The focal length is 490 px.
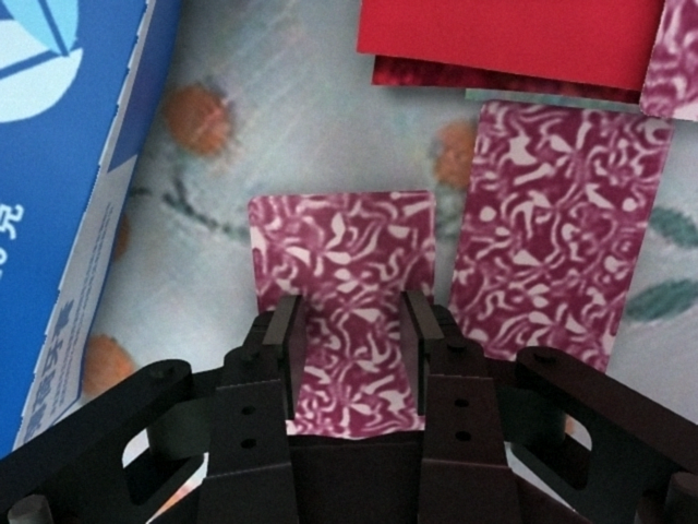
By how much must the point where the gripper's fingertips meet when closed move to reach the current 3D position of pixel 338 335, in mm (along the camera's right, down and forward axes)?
(-5, 3, 8)

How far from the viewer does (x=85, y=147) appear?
4.24 inches

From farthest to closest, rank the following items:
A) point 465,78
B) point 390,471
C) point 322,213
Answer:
point 322,213
point 465,78
point 390,471

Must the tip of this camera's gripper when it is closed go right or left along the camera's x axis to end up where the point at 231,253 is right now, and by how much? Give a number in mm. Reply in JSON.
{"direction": "left", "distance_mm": 38}

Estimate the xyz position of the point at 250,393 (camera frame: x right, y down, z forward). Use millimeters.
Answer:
(-18, 24, 90)

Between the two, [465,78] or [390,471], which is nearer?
[390,471]

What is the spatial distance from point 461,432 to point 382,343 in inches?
3.40

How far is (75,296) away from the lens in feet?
0.436

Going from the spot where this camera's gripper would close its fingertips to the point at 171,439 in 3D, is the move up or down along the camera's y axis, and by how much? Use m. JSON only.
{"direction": "down", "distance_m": 0.018}

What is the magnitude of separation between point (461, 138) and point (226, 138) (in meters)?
0.070

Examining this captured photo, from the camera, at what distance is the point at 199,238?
15.5 cm

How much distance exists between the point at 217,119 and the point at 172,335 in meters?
0.072

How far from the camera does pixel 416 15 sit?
11.5 cm

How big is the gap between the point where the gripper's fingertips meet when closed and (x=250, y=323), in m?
0.035

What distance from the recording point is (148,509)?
9.9 centimetres

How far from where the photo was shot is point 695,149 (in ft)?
0.483

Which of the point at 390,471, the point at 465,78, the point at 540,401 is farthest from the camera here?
the point at 465,78

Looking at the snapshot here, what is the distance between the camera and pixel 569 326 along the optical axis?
16.2 cm

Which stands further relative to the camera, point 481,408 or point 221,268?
point 221,268

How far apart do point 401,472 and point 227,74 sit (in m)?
0.115

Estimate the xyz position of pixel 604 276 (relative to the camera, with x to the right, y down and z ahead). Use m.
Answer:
(0.081, 0.005, 0.157)

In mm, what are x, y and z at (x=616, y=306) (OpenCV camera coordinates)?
(87, 14, 160)

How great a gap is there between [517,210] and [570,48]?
4.7 cm

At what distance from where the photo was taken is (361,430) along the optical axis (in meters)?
0.174

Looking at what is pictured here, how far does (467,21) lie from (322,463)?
10.2cm

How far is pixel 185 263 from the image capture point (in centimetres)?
15.8

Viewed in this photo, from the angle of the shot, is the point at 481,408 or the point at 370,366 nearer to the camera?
the point at 481,408
